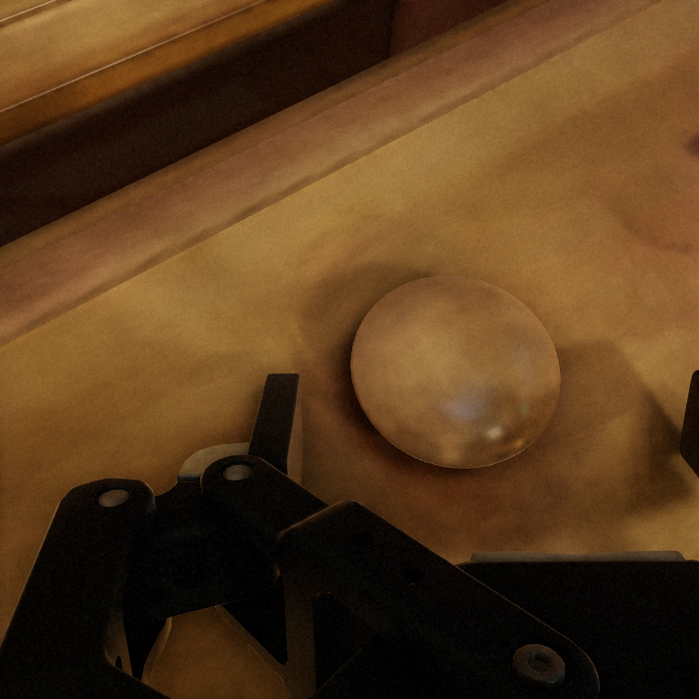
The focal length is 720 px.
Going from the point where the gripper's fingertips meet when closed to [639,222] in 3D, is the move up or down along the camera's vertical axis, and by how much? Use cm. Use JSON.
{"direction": "up", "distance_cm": 4.3}

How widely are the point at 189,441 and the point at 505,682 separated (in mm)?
106

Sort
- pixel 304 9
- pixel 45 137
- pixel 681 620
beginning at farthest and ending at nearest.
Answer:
pixel 45 137
pixel 304 9
pixel 681 620

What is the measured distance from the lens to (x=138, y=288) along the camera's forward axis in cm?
17.9

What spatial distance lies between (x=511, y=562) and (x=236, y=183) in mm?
138

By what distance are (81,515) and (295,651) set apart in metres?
0.037

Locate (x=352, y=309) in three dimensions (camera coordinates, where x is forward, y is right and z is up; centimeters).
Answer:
(18.0, 0.1, 1.0)

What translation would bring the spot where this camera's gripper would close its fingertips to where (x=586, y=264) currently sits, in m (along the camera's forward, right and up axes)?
(0.016, 0.030, 0.031)

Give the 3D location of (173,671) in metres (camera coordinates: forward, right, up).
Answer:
(0.142, -0.035, -0.063)

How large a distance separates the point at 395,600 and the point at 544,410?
0.080 metres

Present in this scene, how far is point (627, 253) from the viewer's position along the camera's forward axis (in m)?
0.191

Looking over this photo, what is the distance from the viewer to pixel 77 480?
15.8cm

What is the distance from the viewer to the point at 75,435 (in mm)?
162

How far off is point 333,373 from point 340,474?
0.081 feet

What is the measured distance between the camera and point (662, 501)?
0.533 ft

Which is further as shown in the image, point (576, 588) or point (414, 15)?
point (414, 15)

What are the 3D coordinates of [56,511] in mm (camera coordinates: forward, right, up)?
(107, -43, -24)

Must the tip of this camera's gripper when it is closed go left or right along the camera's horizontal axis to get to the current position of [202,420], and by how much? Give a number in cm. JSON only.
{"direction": "left", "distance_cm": 6.5}

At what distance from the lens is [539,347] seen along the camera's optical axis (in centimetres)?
15.6

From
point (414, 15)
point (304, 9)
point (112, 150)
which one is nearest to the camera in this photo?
point (304, 9)

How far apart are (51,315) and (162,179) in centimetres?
8.3

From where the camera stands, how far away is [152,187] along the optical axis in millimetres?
243

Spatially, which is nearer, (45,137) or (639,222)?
(639,222)

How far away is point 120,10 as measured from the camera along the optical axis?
21.7cm

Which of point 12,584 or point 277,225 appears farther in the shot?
point 277,225

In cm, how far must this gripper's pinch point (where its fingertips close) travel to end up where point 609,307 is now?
4.1

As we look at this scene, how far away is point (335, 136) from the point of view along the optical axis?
209mm
